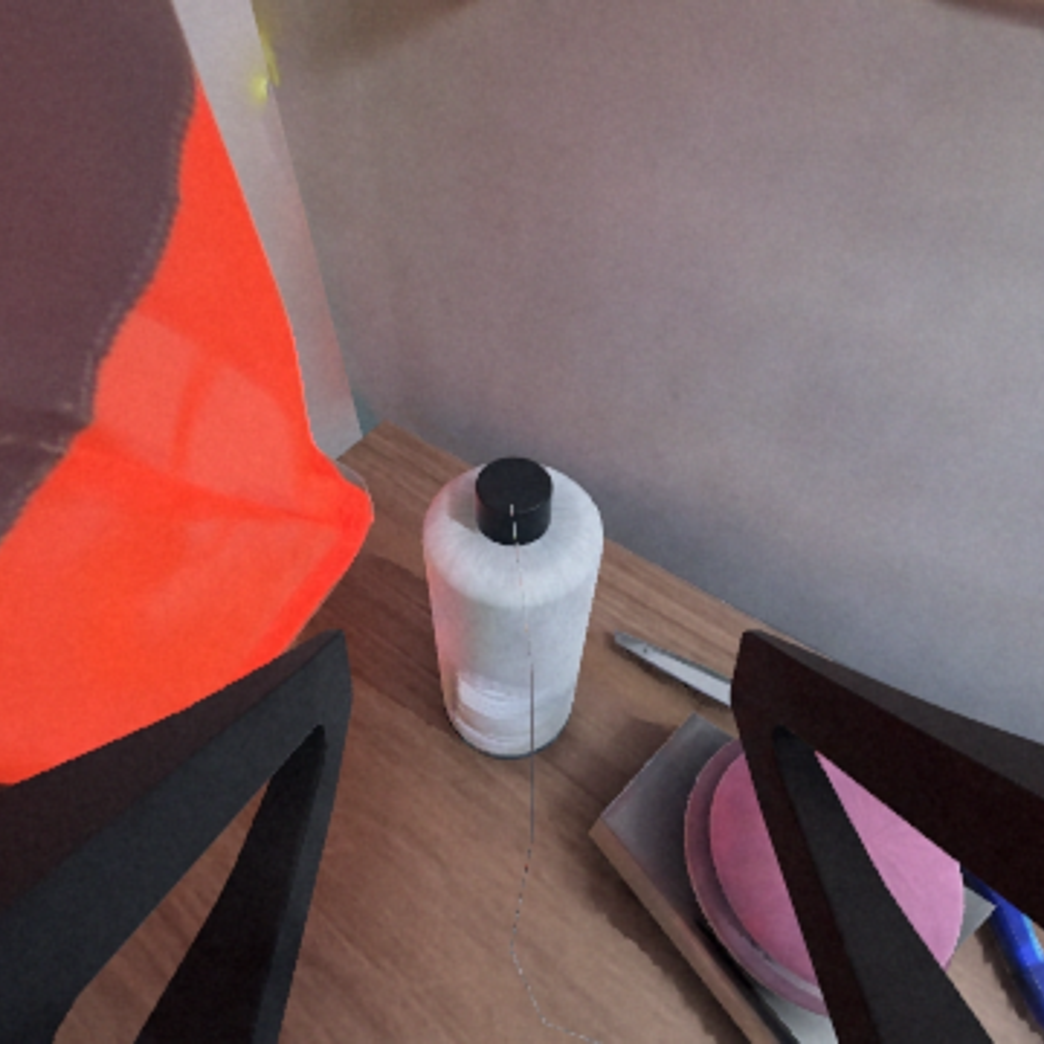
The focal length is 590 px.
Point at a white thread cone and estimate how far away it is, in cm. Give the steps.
Pixel: (503, 668)
Endpoints: (432, 607), (591, 607)
Size in the image = 591 - 432 = 159 px
Actual size ≈ 4.1 cm
Distance = focal length * actual size / size in the image = 590 * 4.1 / 159 = 15.2 cm
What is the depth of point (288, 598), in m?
0.17
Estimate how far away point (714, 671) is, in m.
0.23
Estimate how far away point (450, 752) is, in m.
0.22
